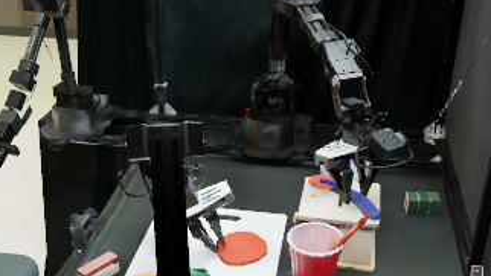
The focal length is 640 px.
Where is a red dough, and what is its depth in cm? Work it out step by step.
Position in the image: (237, 244)
Opposite edges: (216, 253), (266, 243)
Span in pixels = sqrt((266 - 216)^2 + (253 - 243)^2) = 51 px
Physical span: about 10.2 cm
Depth = focal length * physical span / span in pixels = 640 * 10.2 / 51 = 128.0 cm
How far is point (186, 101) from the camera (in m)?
1.781
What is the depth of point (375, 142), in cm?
108.1
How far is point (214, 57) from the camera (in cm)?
170.8
